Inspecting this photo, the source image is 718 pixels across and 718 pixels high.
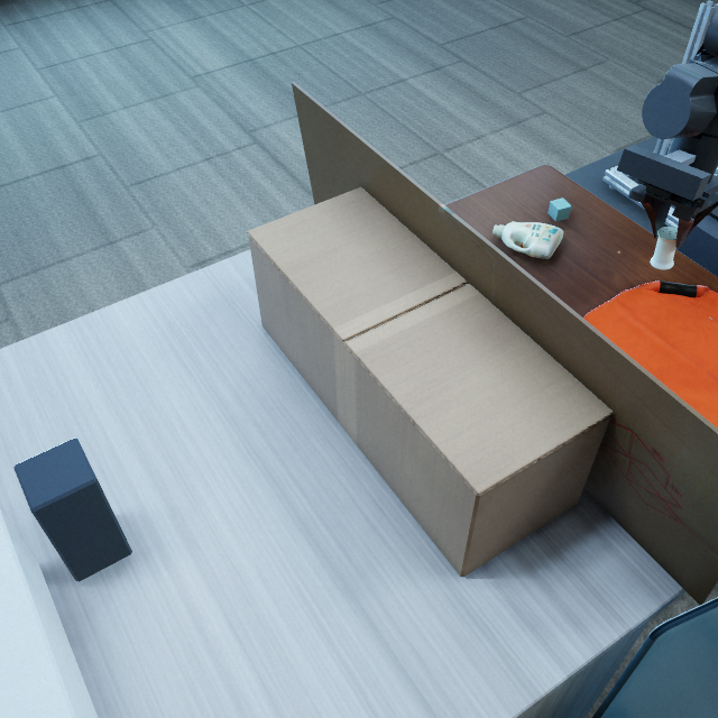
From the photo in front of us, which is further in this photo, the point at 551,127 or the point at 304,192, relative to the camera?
the point at 551,127

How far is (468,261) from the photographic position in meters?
0.906

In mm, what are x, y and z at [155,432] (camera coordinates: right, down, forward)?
(-275, 99, 1010)

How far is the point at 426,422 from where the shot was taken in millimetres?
785

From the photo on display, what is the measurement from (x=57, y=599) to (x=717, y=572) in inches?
28.37

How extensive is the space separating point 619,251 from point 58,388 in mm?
829

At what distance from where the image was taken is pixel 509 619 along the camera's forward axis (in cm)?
82.9

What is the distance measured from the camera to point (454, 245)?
3.001ft

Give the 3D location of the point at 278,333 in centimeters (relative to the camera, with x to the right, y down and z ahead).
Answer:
(-11.6, -3.6, 107.9)

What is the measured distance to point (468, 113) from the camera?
2.808m

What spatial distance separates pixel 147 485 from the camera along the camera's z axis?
953mm

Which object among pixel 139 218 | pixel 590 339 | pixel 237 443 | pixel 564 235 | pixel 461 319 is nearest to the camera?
pixel 590 339

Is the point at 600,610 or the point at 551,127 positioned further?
the point at 551,127

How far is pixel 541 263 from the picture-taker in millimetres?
1067

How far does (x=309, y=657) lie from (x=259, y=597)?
0.298 ft

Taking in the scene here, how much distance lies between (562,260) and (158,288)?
62.9cm

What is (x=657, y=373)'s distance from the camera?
92.0cm

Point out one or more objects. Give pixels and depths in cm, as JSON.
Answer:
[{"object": "flat cardboard sheet", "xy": [638, 473], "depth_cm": 81.1}, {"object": "white spool shaped shaker", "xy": [669, 236], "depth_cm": 94.8}, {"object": "white detergent bottle", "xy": [542, 239], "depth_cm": 105.5}, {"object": "shipping box", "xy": [497, 463], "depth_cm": 74.9}]
